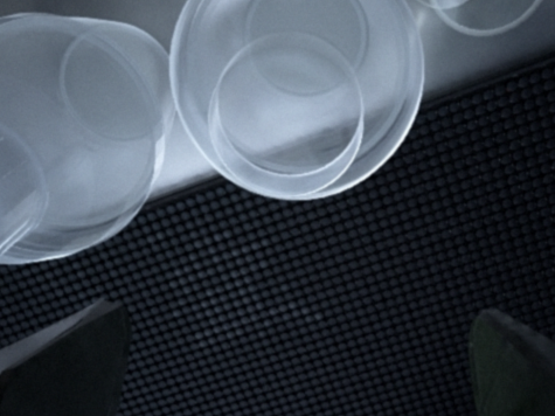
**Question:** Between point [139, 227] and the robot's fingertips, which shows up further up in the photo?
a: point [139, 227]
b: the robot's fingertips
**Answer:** a

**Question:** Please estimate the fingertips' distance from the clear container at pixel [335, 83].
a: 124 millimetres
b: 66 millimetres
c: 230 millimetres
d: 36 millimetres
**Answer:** b

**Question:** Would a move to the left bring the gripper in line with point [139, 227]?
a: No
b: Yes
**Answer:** b

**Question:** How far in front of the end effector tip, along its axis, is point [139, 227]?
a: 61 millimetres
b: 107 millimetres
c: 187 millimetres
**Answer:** c

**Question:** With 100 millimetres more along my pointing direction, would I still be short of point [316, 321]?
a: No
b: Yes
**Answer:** b

